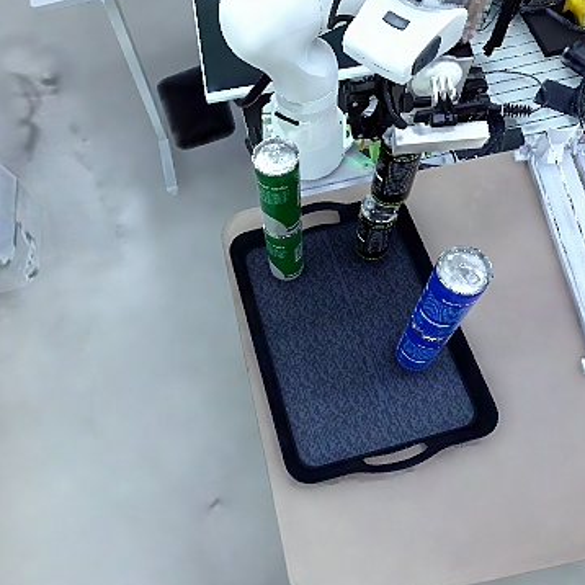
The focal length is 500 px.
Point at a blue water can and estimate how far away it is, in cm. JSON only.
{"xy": [415, 357], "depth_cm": 65.5}
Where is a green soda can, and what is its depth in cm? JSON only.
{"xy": [272, 195], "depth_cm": 57.9}
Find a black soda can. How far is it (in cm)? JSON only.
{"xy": [378, 223], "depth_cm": 68.1}
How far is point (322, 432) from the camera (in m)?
0.692
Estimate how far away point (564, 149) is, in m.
0.827
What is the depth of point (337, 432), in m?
0.690
